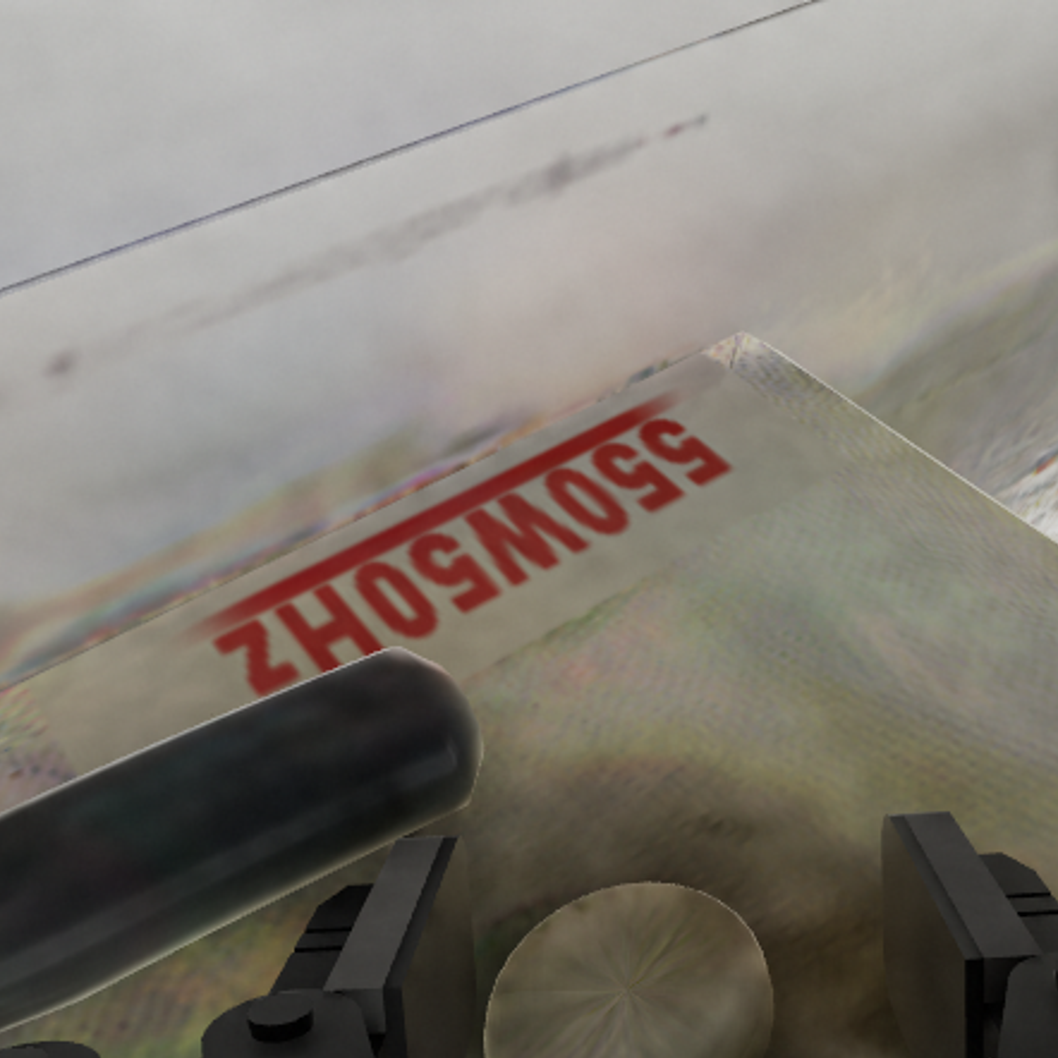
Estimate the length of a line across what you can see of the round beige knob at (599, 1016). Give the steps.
Actual size ≈ 3.3 cm
Edges: (485, 1016), (772, 1016)
Size in the image = 772 - 485 = 287 px
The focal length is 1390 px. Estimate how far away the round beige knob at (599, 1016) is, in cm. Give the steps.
Distance from the camera = focal length × actual size / size in the image = 1390 × 3.3 / 287 = 16.0 cm
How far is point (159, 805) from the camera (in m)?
0.141
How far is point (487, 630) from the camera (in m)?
0.209
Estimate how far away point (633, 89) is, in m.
0.225
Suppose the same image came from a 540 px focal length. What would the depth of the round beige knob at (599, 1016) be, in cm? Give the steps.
Distance from the camera = focal length × actual size / size in the image = 540 × 3.3 / 287 = 6.2 cm
